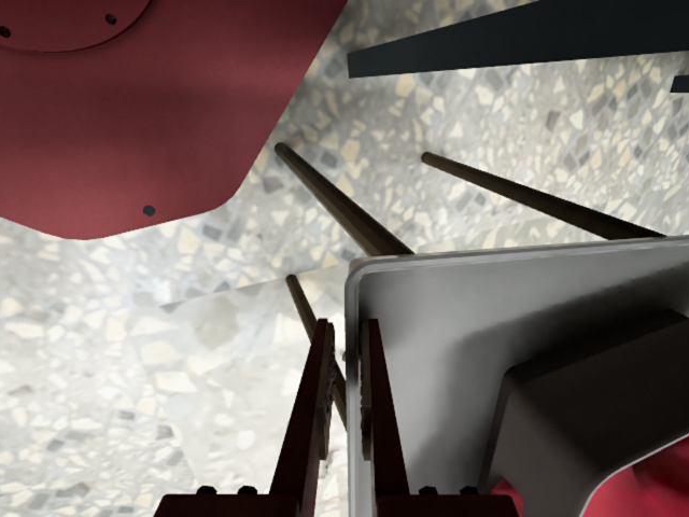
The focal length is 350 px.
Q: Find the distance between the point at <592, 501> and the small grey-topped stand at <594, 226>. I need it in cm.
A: 34.0
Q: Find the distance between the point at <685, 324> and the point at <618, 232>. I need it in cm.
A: 25.8
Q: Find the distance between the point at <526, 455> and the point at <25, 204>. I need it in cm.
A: 50.6
